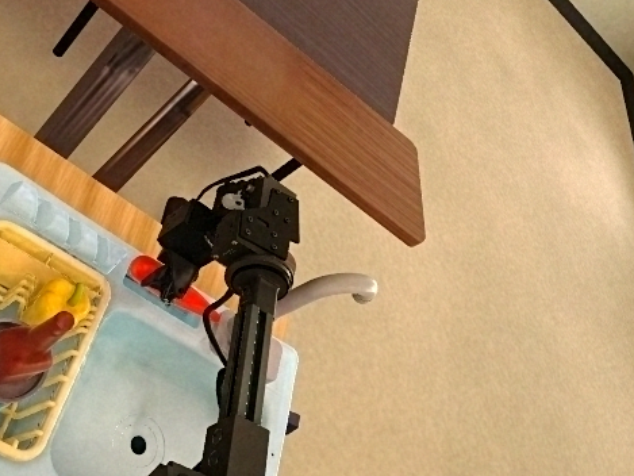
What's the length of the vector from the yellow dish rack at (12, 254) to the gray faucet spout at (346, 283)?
30.0 cm
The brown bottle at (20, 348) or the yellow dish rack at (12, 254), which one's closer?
The brown bottle is closer.
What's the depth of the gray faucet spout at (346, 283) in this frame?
I'd say 65.5 cm.
